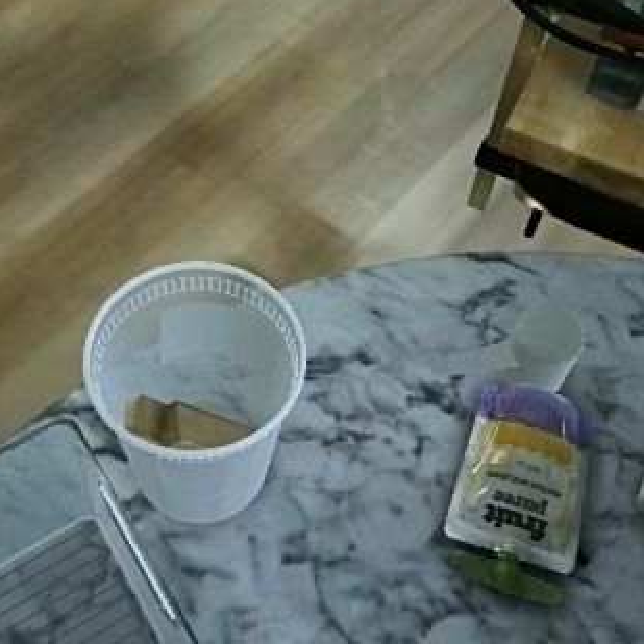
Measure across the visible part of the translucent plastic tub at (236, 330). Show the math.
Real size: about 14.1 cm
Edge pixels: (144, 273), (263, 481)
Size in pixels = sqrt((263 - 144)^2 + (481 - 273)^2) = 240 px
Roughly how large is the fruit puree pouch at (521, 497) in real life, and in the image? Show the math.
Real size: about 11.1 cm
Edge pixels: (506, 559), (548, 389)
Size in pixels = sqrt((548 - 506)^2 + (559 - 389)^2) = 175 px
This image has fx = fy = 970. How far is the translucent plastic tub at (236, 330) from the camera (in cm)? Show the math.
Depth = focal length * real size / size in pixels = 970 * 14.1 / 240 = 57.0 cm
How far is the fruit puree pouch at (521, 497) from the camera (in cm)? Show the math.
Depth = focal length * real size / size in pixels = 970 * 11.1 / 175 = 61.5 cm
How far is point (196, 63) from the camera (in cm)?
190.9
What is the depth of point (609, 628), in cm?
56.9
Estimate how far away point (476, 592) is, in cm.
57.8
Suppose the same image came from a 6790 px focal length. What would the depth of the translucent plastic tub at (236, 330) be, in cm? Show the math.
Depth = focal length * real size / size in pixels = 6790 * 14.1 / 240 = 398.9 cm
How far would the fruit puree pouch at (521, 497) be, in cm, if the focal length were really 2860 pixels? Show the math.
Depth = focal length * real size / size in pixels = 2860 * 11.1 / 175 = 181.4 cm
